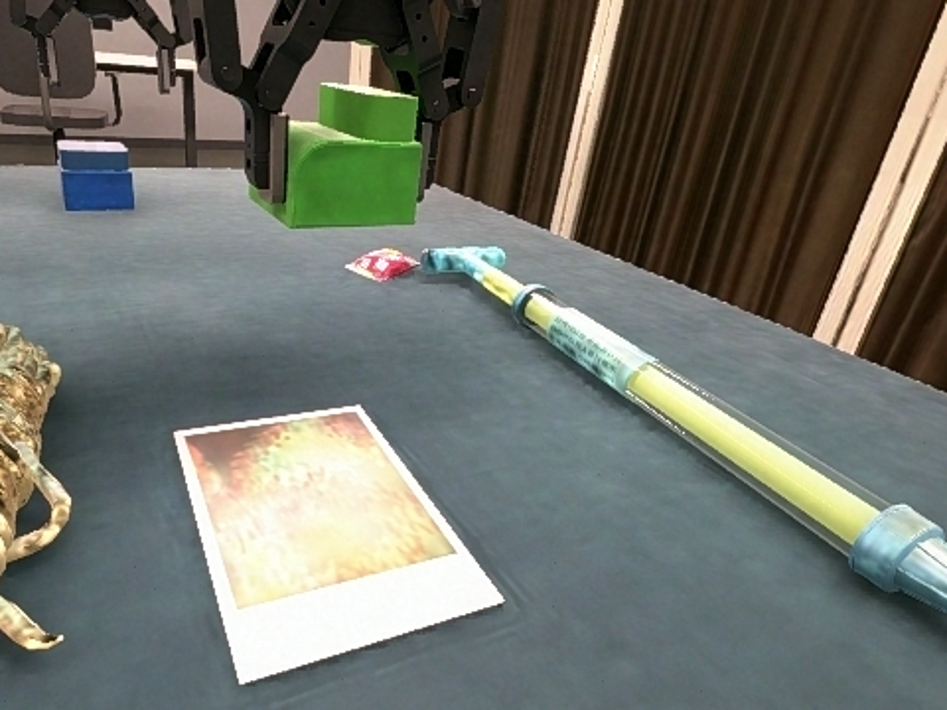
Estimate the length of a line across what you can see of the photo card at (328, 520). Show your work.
True span ≈ 9.0 cm
Edge pixels: (207, 558), (424, 491)
Span in the image = √((424 - 207)² + (558 - 491)²) = 227 px
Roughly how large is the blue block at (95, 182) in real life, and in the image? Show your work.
True span ≈ 6.8 cm
Edge pixels: (95, 142), (95, 210)
Span in the image = 210 - 142 = 68 px
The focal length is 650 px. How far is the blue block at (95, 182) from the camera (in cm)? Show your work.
Depth = focal length · true span / span in the image = 650 · 6.8 / 68 = 65.0 cm
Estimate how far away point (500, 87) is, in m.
1.198
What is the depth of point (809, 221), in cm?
89.8
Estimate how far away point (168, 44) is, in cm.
59.3
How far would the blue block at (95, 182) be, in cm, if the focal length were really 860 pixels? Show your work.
Depth = focal length · true span / span in the image = 860 · 6.8 / 68 = 86.0 cm
